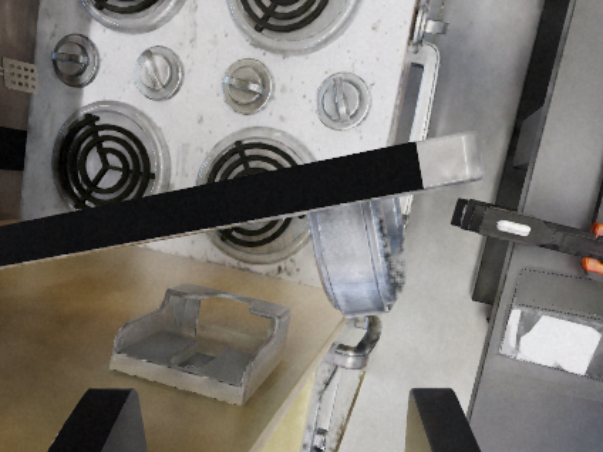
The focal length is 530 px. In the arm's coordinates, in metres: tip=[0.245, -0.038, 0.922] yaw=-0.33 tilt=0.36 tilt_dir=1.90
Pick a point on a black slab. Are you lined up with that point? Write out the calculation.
Black slab: pixel (349, 198)
Where the gripper would land: (418, 211)
Gap right in the image ≈ 0.009 m (measured in the arm's xy plane; from this camera angle, the point appears left of the landing spot)
Gap up in the image ≈ 0.036 m
Image right, in the arm's axes = (cos(yaw), sin(yaw)) = (cos(-0.33), sin(-0.33)) = (0.946, -0.324)
Image up, in the arm's axes = (-sin(yaw), cos(yaw)) = (0.324, 0.946)
Move = gap right × image right + gap up × image up = 0.009 × (0.946, -0.324) + 0.036 × (0.324, 0.946) = (0.020, 0.031) m
Goal = tip + move = (0.245, -0.038) + (0.020, 0.031) = (0.265, -0.007) m
Length of the move = √(0.020² + 0.031²) = 0.037 m
Lined up (within 0.02 m)? 0.037 ≥ 0.02, so no
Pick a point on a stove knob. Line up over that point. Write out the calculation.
Stove knob: pixel (336, 104)
Where the gripper would land: (418, 211)
Gap right in the image ≈ -0.063 m
Gap up in the image ≈ 0.117 m
Image right, in the arm's axes = (cos(yaw), sin(yaw)) = (cos(-0.33), sin(-0.33)) = (0.946, -0.324)
Image up, in the arm's axes = (-sin(yaw), cos(yaw)) = (0.324, 0.946)
Move = gap right × image right + gap up × image up = -0.063 × (0.946, -0.324) + 0.117 × (0.324, 0.946) = (-0.022, 0.131) m
Goal = tip + move = (0.245, -0.038) + (-0.022, 0.131) = (0.223, 0.093) m
Length of the move = √((-0.022)² + 0.131²) = 0.133 m
Already lined up (within 0.02 m)? 0.133 ≥ 0.02, so no
